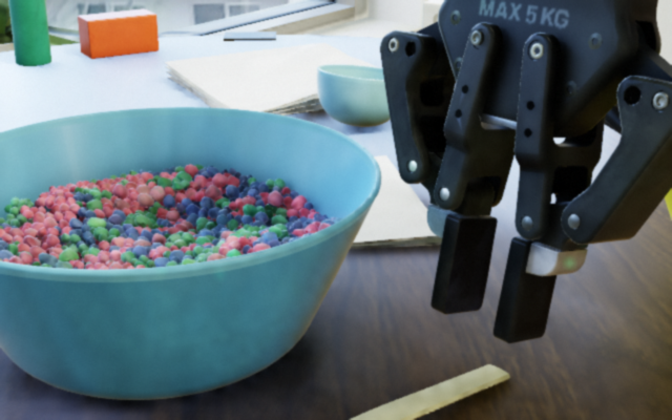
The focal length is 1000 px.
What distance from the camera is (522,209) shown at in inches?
13.29

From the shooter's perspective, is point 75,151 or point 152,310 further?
point 75,151

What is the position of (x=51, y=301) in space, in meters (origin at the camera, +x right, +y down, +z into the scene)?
(-0.088, 0.028, 0.311)

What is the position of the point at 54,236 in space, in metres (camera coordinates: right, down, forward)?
(-0.111, 0.011, 0.396)

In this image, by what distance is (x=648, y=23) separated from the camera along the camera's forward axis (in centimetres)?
31.9

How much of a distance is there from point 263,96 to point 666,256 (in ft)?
1.06

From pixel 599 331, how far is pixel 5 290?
230 millimetres

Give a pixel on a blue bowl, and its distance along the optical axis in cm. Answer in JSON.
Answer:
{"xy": [174, 311], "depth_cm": 31.5}

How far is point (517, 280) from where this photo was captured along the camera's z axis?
34.4 centimetres

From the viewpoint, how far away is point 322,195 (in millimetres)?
423

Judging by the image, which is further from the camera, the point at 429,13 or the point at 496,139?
the point at 429,13

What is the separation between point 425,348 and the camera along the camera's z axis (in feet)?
1.29

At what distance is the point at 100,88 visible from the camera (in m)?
0.75

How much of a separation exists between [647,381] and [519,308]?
0.06m

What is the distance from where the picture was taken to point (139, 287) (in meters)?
0.30

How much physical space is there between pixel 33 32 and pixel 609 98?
0.59 meters

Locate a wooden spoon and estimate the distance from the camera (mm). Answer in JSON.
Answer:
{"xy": [486, 374], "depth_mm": 367}

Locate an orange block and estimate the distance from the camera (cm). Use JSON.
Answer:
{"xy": [134, 26], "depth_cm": 84.8}

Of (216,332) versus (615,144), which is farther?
(615,144)

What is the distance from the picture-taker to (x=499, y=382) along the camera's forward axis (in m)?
0.37
